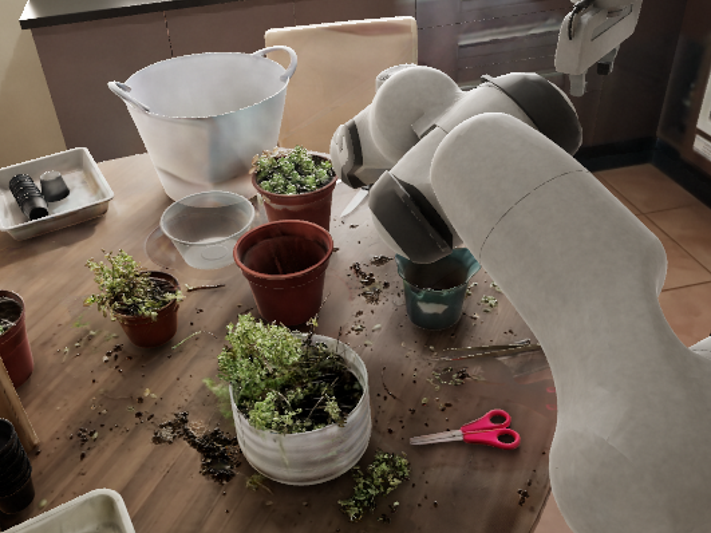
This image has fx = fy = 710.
Tell me the distance between the camera and the empty terracotta pot located at <299, 273>. (Unit: m) A rough figure will do. Number only.
Answer:
1.0
Which has the larger depth value, the clear plastic bowl located at <212, 226> or the spot at pixel <409, 111>?
Answer:
clear plastic bowl located at <212, 226>
What is the direct line distance between the clear plastic bowl located at <212, 226> and the empty terracotta pot located at <299, 273>? (Unit: m) A rough figure will do. Number only.
Answer:
0.3
In three-dimensional space, how far apart are the spot at pixel <348, 263> and the white planter located at <292, 395>? (Unit: m) A rough figure will do. Number only.
Answer:
0.4
distance from the spot at pixel <55, 34> to the spot at pixel <117, 99>? (Unit: m) A rough figure will do. Number only.
Answer:
0.3
How far from the camera would you say the spot at pixel <348, 263> is? (Unit: m) A rough figure will do. Number only.
Answer:
1.2
